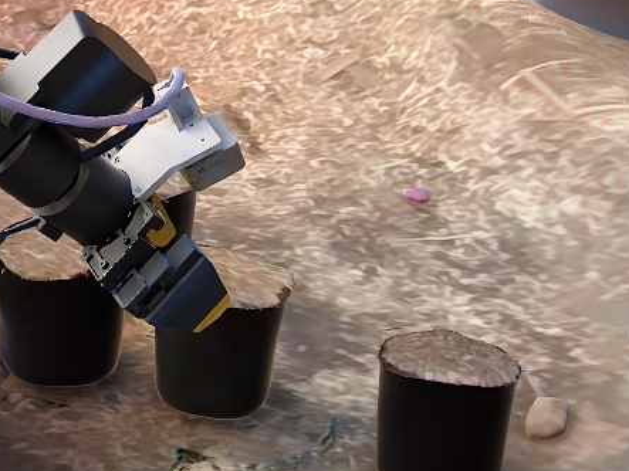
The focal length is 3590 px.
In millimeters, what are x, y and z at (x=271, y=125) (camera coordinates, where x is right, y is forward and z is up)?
(-35, 2959, 91)

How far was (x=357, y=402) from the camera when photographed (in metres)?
2.642

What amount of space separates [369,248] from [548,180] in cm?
16.2

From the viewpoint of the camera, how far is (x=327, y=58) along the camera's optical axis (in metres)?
3.013

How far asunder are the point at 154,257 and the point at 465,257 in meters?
0.448

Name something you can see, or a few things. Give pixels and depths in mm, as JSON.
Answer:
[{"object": "filled black container", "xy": [429, 414], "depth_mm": 2487}, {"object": "small tan chunk", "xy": [551, 417], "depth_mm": 2614}]

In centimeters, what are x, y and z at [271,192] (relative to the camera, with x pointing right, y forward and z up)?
(-3.4, 288.0, 3.5)

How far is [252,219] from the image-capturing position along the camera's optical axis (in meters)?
2.845

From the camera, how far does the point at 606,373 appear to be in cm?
267.2

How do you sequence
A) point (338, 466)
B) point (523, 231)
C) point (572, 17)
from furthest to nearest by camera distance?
point (572, 17) → point (523, 231) → point (338, 466)

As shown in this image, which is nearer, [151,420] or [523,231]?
[151,420]

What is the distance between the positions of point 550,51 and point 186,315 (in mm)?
636

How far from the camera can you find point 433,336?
2535 millimetres

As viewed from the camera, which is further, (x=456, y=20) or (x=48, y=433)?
(x=456, y=20)

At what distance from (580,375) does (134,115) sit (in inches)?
19.94

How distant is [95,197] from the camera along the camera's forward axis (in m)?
2.409

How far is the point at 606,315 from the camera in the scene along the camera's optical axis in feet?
8.991

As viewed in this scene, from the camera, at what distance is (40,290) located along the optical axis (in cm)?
257.9
